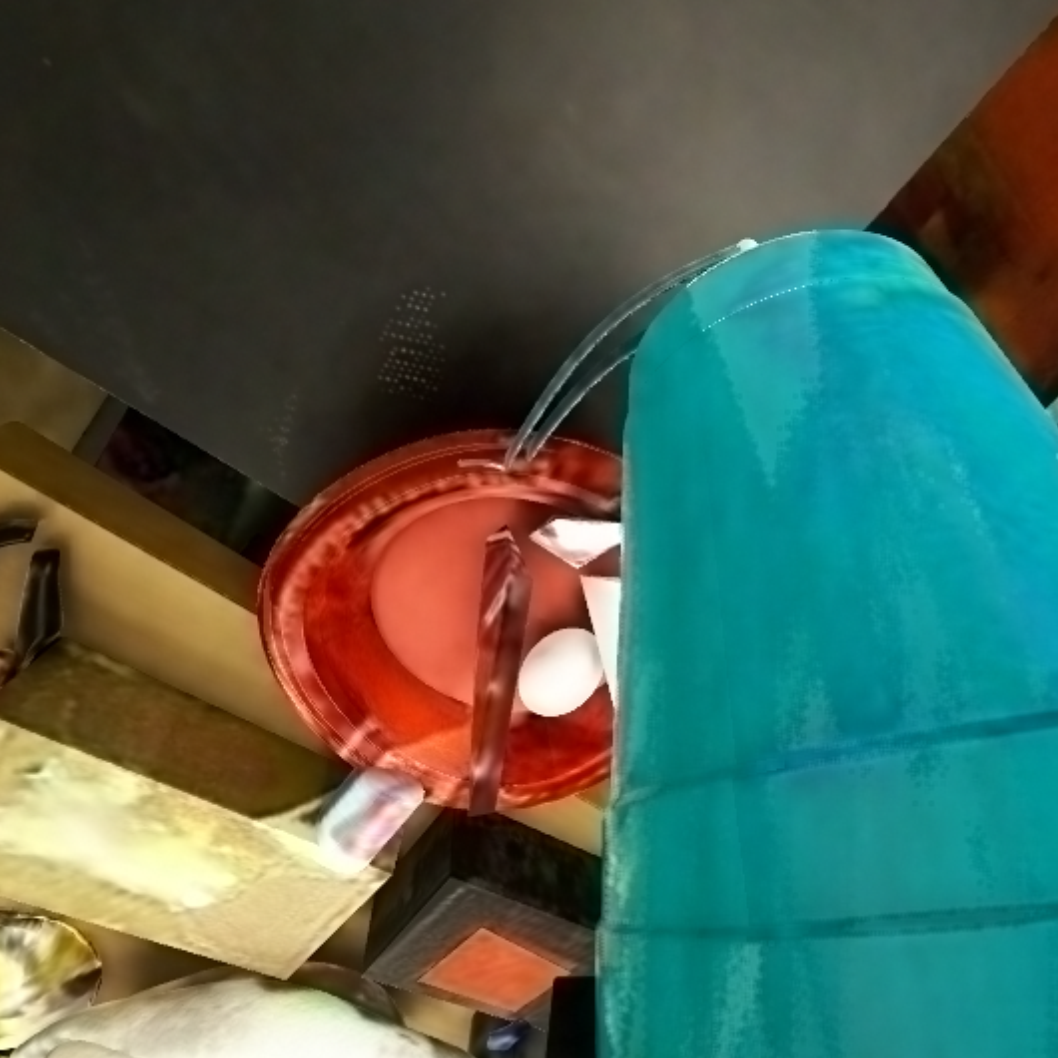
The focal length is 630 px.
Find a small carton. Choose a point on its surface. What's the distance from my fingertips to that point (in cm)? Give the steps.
Where the fingertips would meet: at (626, 1032), depth ≈ 8.7 cm
Small carton: at (234, 849), depth ≈ 25.3 cm
Ahead = object depth − fingertip depth = 25.3 − 8.7 = 16.6 cm
Right of the fingertips ≈ -14.9 cm
Down from the fingertips ≈ 5.3 cm
Straight-line distance = √(ahead² + right² + down²) = √(16.6² + (-14.9)² + 5.3²) = 22.9 cm
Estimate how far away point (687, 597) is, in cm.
7.8
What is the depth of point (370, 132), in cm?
20.6
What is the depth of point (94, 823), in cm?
23.7
